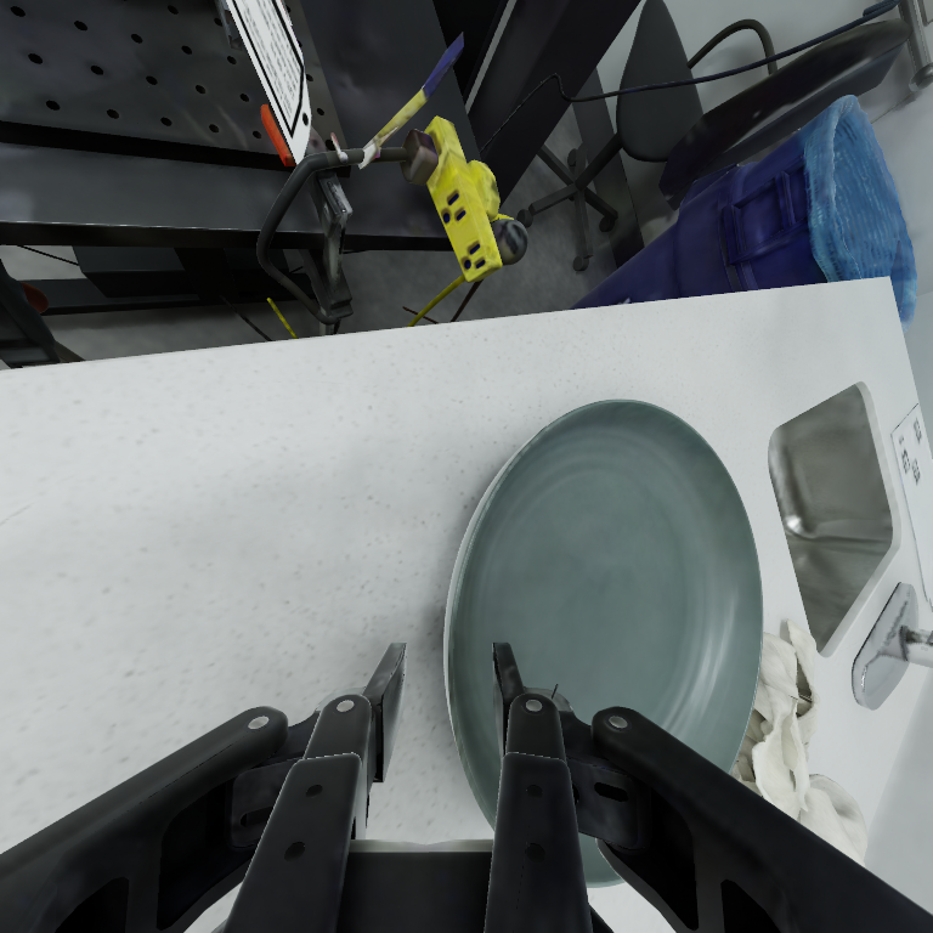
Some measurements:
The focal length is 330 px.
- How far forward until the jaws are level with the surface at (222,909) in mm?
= 5
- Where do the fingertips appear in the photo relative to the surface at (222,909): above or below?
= above
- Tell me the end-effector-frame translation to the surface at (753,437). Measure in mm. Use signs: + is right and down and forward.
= [296, -125, 194]
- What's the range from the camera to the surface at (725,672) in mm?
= 237
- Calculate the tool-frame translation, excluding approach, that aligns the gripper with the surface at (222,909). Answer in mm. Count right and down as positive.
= [-84, 88]
